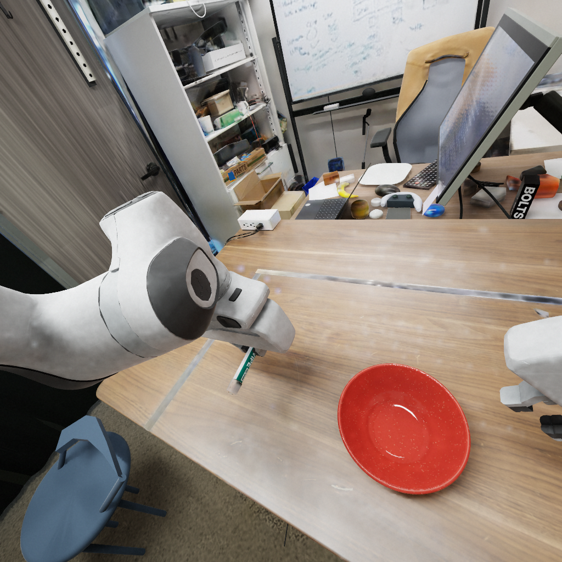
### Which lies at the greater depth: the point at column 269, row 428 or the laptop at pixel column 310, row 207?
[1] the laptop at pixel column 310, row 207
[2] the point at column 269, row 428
[1] the laptop at pixel column 310, row 207

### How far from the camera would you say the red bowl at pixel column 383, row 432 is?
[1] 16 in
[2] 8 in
[1] 16 in

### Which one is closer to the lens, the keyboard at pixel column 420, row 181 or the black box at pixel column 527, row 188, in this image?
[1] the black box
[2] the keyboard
[1] the black box

